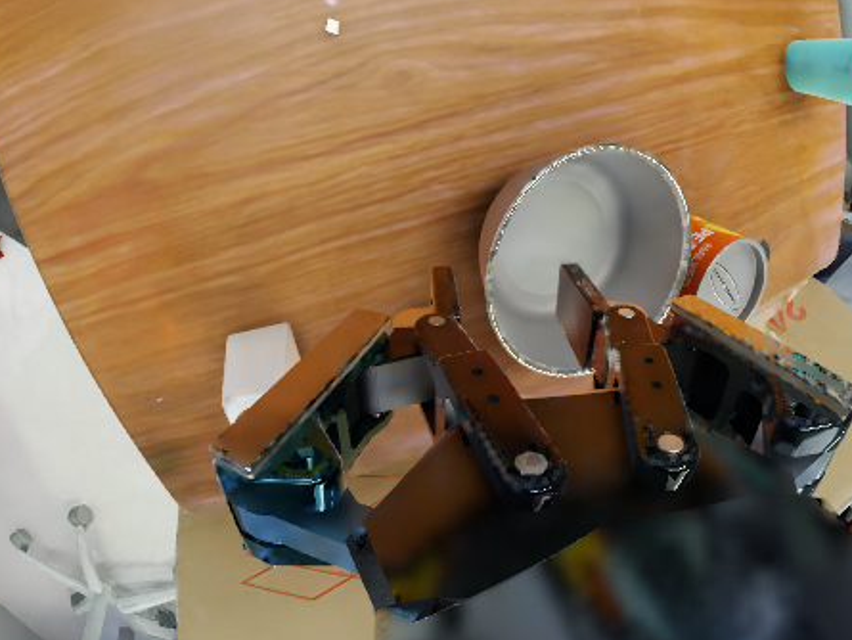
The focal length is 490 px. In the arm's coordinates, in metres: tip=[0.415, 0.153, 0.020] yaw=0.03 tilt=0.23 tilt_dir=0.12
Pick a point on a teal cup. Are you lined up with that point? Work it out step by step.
Teal cup: pixel (807, 62)
Where the gripper would land: (441, 225)
Offset right in the picture ≈ 0.261 m
Offset up in the picture ≈ 0.103 m
Picture right, in the arm's axes = (cos(yaw), sin(yaw)) = (cos(0.03), sin(0.03)) = (1.000, 0.030)
Picture up, in the arm's axes = (-sin(yaw), cos(yaw)) = (-0.030, 1.000)
Move = offset right · picture right + offset up · picture up = 0.261 · (1.000, 0.030) + 0.103 · (-0.030, 1.000) = (0.258, 0.111) m
Target = tip + move = (0.415, 0.153) + (0.258, 0.111) = (0.673, 0.264) m
Length of the move = √(0.258² + 0.111²) = 0.281 m
Lined up (within 0.02 m)? 0.281 ≥ 0.02, so no
